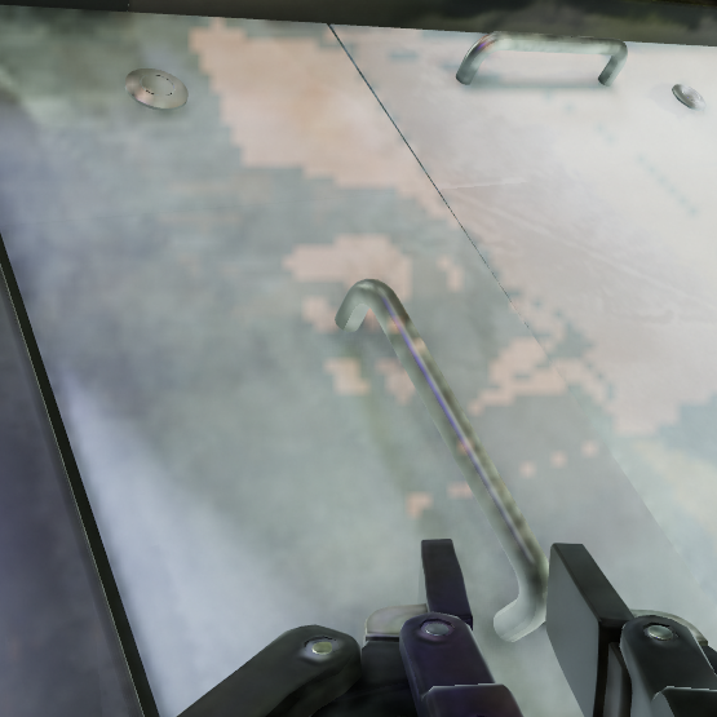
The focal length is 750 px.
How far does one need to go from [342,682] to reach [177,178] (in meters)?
0.193

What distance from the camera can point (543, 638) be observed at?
20.1 cm

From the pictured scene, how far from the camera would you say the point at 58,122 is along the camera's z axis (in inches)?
10.02

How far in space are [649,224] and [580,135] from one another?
60mm

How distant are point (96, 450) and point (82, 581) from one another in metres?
0.050

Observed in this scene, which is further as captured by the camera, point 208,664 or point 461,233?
point 461,233

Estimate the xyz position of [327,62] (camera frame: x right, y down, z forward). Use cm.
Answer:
(-1.3, -13.0, 33.0)

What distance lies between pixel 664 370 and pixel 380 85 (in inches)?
6.82

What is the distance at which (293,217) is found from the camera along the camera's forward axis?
0.266 m

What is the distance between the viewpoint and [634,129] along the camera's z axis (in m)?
0.393

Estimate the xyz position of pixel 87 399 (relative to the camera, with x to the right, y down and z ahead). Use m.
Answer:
(-0.071, 0.011, 0.199)

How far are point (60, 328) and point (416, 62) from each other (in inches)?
8.93

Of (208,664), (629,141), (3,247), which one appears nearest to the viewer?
(208,664)

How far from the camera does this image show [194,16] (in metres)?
0.317

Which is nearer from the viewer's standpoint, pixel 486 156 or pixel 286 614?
pixel 286 614

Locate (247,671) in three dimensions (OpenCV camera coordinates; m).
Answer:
(-0.016, 0.045, 0.108)

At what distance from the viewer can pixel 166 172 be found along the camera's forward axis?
0.845 feet

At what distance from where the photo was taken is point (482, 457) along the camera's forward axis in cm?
18.8

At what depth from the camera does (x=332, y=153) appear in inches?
11.59

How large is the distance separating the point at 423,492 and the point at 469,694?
121mm

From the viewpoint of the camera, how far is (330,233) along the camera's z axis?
0.267m

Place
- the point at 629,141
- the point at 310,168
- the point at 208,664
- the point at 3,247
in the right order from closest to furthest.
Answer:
the point at 208,664, the point at 3,247, the point at 310,168, the point at 629,141
